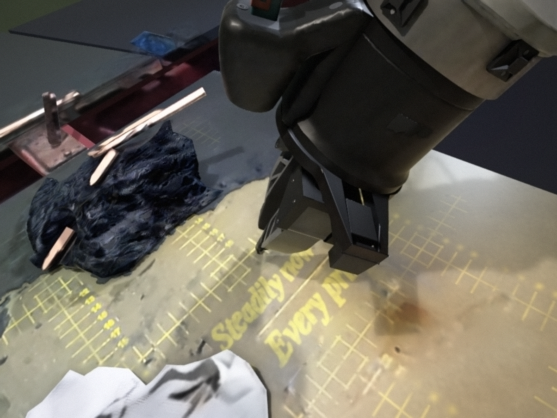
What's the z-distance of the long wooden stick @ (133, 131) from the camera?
11.6 in
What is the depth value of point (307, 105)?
6.3 in
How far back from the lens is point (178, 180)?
11.3 in
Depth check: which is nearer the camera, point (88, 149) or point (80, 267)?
Point (80, 267)
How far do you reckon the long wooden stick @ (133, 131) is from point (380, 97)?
8.9 in
